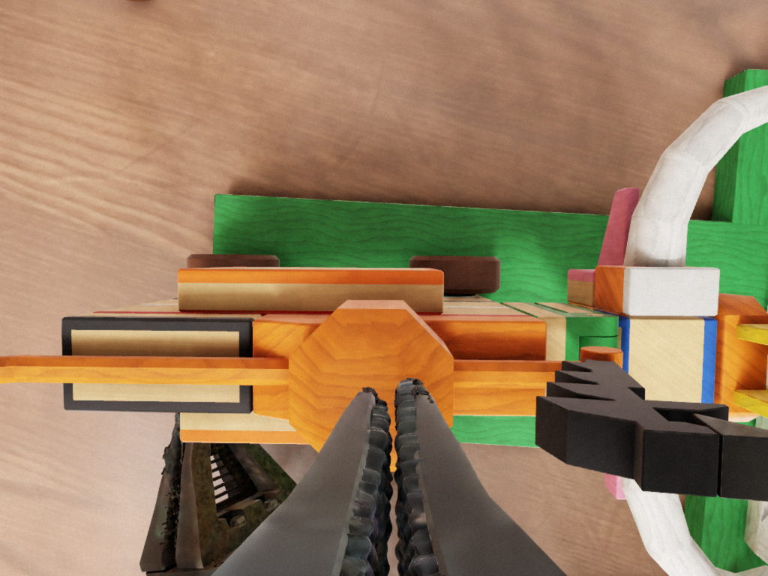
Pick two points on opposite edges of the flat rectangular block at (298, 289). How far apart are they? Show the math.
Actual size ≈ 9.5 cm
Edges: (177, 289), (443, 291)
Size in pixels = sqrt((443 - 177)^2 + (291 - 289)^2) = 266 px
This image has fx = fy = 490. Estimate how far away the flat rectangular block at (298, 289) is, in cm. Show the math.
Distance from the camera = focal length * actual size / size in pixels = 490 * 9.5 / 266 = 17.5 cm
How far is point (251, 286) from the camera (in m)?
0.176
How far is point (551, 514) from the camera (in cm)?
34.1
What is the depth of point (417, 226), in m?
0.310
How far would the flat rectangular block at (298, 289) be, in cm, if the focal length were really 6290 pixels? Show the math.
Distance from the camera = focal length * actual size / size in pixels = 6290 * 9.5 / 266 = 224.6 cm
